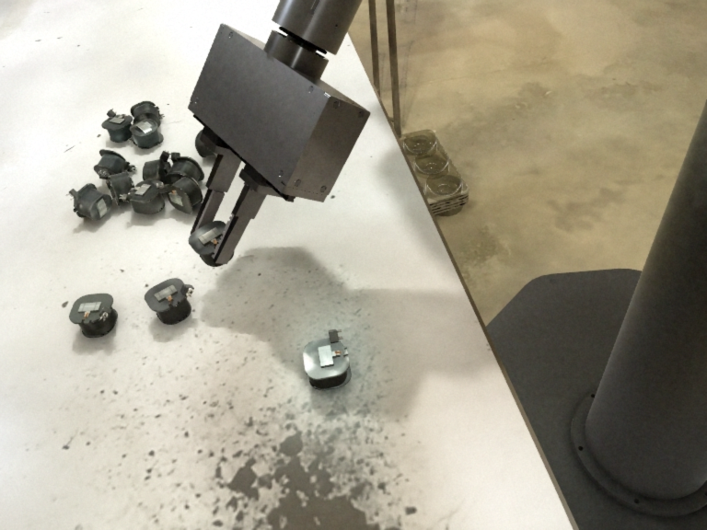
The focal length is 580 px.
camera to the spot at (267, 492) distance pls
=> It's 37.7 cm away.
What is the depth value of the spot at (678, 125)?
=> Maybe 197.7 cm.
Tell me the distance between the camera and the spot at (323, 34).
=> Around 40.1 cm.
